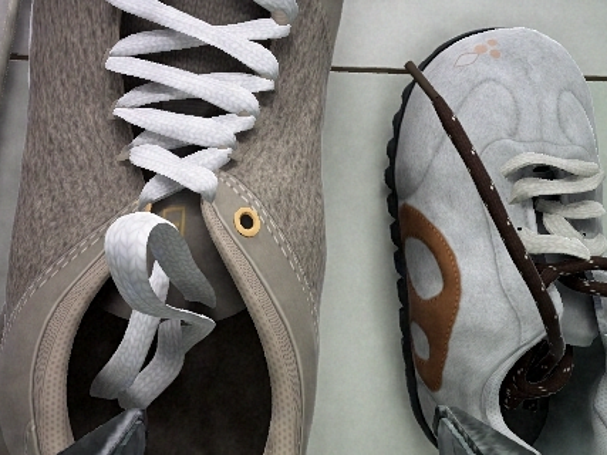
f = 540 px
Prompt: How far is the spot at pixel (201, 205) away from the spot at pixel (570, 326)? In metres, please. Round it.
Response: 0.12m

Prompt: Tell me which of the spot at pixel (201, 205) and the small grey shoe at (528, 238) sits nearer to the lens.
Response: the spot at pixel (201, 205)

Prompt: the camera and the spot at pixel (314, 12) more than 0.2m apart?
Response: no

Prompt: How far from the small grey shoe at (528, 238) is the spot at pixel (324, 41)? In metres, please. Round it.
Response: 0.09m

